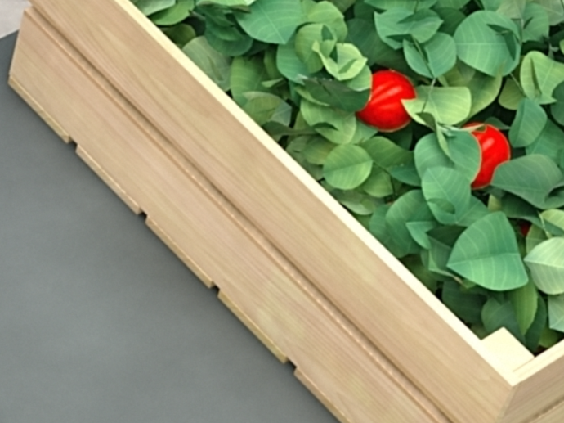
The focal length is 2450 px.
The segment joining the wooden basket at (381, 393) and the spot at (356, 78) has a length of 0.20m.
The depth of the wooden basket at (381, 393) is 1.49m.
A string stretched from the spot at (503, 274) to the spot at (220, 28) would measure 0.25m.
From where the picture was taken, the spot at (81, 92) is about 1.60m away.
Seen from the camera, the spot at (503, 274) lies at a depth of 1.42m.
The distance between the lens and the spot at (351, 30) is 1.61m.
